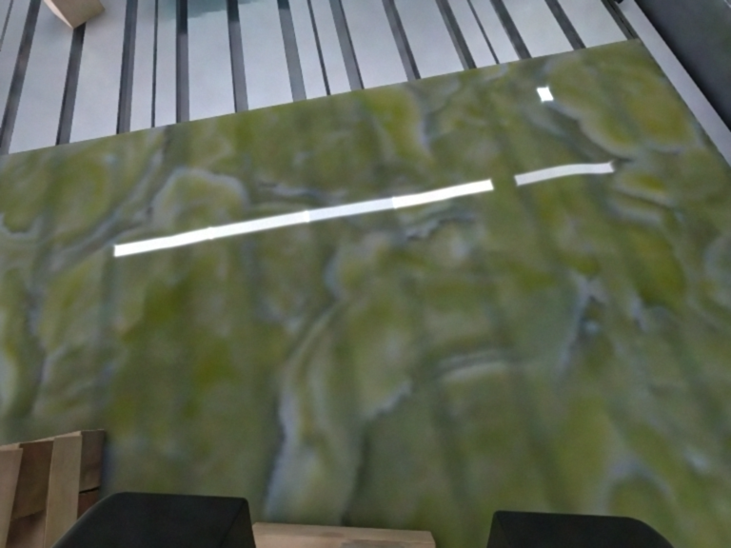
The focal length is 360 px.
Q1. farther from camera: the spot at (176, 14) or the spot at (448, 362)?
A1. the spot at (176, 14)

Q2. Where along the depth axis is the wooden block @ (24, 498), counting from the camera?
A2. 4.9 inches

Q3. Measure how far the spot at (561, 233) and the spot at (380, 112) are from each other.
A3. 5.3 inches

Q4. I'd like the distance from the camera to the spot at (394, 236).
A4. 7.9 inches

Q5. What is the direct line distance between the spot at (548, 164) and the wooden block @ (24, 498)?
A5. 11.3 inches

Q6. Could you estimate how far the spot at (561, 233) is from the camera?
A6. 7.8 inches

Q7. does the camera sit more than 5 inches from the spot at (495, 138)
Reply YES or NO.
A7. YES

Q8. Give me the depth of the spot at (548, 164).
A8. 8.4 inches

